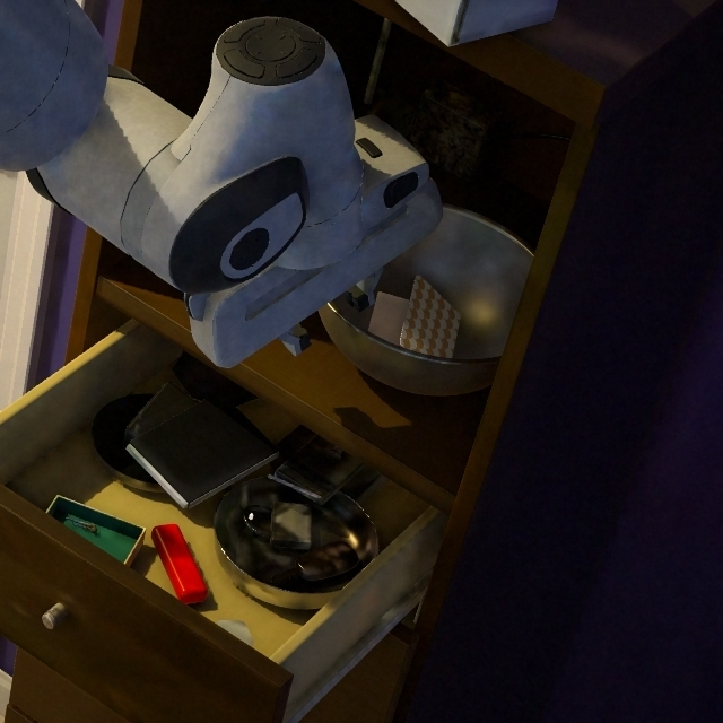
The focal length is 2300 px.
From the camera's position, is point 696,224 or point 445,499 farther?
point 696,224

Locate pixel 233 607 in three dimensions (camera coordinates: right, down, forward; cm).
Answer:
(-9.5, 18.1, 169.7)

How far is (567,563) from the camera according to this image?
2008 millimetres

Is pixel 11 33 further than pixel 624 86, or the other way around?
pixel 624 86

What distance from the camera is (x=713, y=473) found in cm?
204.1

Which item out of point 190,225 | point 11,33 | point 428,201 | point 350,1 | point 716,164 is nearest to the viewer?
point 11,33

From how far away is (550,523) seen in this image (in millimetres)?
1876

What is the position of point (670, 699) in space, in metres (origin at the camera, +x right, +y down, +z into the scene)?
(0.295, 0.323, 2.196)

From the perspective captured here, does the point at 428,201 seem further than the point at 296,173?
Yes

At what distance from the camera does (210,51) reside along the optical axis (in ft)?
5.682

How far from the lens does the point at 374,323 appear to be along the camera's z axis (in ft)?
5.814

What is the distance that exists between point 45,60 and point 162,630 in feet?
1.553

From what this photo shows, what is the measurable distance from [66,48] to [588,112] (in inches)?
13.92

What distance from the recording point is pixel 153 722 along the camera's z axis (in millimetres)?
1592

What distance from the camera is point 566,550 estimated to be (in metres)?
1.979

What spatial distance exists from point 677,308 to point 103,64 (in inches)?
28.84

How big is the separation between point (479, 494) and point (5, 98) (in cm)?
56.6

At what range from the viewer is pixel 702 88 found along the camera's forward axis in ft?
5.222

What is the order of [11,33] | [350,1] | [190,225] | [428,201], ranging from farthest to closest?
1. [350,1]
2. [428,201]
3. [190,225]
4. [11,33]

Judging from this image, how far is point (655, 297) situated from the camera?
5.860 feet

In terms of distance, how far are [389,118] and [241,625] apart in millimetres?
498

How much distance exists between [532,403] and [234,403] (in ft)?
1.007

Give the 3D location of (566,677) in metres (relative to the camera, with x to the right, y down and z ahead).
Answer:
(0.202, 0.310, 2.260)
